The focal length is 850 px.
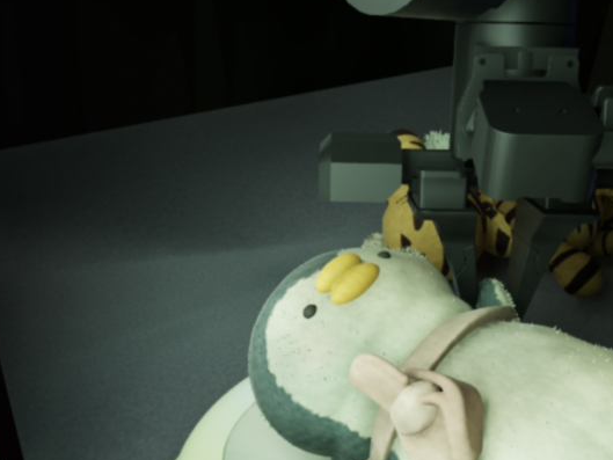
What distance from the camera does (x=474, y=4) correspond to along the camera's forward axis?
14.02 inches

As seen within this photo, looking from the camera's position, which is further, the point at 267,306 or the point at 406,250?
the point at 406,250

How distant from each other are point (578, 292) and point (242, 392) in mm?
254

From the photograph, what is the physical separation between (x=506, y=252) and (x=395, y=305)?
27.4cm

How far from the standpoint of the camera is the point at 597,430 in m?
0.295

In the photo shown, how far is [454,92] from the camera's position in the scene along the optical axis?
414mm

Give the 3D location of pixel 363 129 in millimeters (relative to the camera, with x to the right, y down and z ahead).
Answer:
(56, -100, 845)

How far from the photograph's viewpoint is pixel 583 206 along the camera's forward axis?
1.357 feet

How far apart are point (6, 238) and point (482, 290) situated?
0.418m

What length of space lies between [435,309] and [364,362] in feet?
0.195

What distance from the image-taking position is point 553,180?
34.8cm

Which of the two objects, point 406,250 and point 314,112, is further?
point 314,112

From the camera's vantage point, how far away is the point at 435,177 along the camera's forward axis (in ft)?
1.334

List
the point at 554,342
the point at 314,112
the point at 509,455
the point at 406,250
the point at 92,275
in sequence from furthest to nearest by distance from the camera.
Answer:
the point at 314,112, the point at 92,275, the point at 406,250, the point at 554,342, the point at 509,455

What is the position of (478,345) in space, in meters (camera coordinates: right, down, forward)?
(0.070, 0.047, 0.342)

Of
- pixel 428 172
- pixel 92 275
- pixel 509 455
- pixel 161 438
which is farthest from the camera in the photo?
pixel 92 275

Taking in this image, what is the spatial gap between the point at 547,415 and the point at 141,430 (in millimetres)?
290

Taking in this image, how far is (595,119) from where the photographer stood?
350mm

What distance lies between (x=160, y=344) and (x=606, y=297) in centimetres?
32.7

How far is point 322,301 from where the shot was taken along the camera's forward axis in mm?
373

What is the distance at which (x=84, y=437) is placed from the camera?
0.512m

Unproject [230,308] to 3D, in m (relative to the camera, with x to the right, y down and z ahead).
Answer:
(-0.055, 0.057, 0.613)

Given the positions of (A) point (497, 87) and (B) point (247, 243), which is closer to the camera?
(A) point (497, 87)
